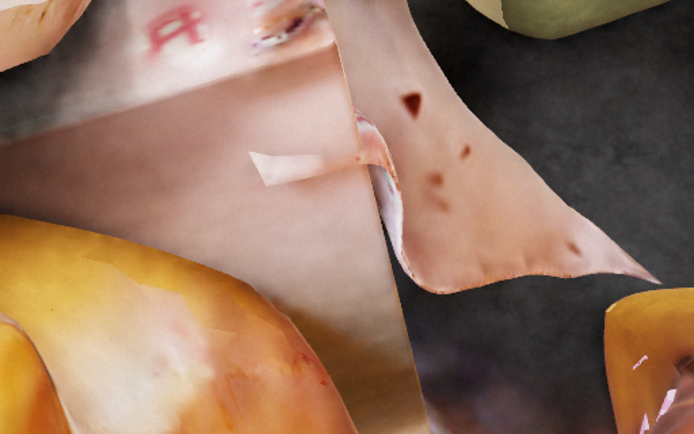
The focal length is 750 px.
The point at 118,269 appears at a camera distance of 31 centimetres.
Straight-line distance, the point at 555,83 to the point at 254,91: 78 centimetres.
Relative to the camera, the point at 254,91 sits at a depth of 26 centimetres.
